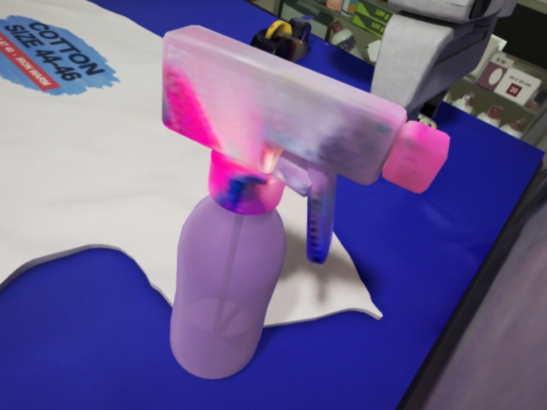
1. Quick one: the spot at [157, 217] or the purple spray bottle @ [222, 254], which is farther out from the camera?
The spot at [157, 217].
2. What's the range from the camera to the spot at [454, 75] (centimeters)? Write numbers in words.
Thirty-six centimetres.
3. What's the distance from my viewpoint to the spot at [11, 247] (centimeters)? Write numbers in words.
Twenty-four centimetres.
4. Give me the direct distance from the purple spray bottle @ [222, 254] to the spot at [9, 190]. Measure in centimeters. Write numbers in words.
Twenty-four centimetres.
5. How far is the spot at [329, 309] from me, looking through this camera (centimeters)? Write numbers in words.
Twenty-five centimetres.
